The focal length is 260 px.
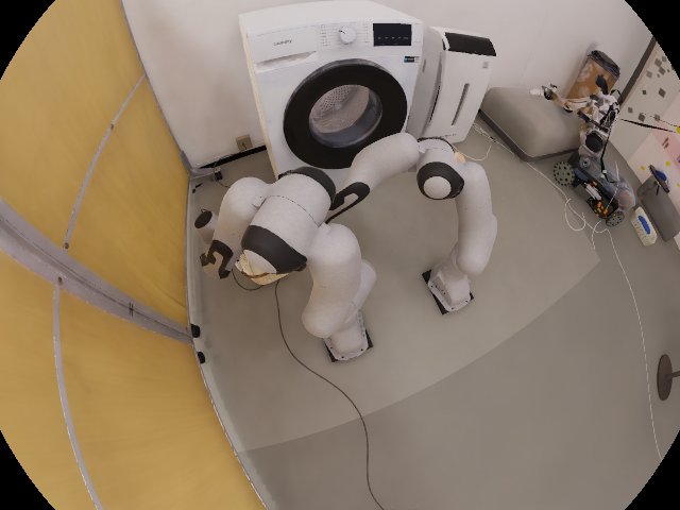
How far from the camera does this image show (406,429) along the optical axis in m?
0.84

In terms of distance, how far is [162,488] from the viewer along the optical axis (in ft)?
1.02

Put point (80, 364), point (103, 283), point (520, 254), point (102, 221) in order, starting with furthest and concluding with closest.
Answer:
point (520, 254)
point (102, 221)
point (103, 283)
point (80, 364)

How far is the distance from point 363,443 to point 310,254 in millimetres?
817

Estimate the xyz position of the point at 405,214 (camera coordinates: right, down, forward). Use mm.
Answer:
(325, -204, 1275)

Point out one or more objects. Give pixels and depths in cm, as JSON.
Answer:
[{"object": "white air purifier", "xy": [464, 80], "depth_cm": 105.5}]

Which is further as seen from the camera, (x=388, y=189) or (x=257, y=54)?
(x=388, y=189)

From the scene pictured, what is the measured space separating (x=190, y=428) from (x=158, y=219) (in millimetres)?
769

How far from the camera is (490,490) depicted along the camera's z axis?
2.214 ft

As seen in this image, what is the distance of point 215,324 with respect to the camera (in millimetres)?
1019

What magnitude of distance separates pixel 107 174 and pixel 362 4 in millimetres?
1132

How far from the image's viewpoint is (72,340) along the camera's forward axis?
12.17 inches

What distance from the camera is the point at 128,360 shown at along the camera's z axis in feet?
1.54

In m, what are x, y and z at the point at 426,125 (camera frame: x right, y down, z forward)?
(0.503, -0.750, 1.350)

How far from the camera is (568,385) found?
33.68 inches

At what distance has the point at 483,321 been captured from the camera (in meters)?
1.03

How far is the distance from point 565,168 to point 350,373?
195.4cm

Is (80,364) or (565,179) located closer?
(80,364)
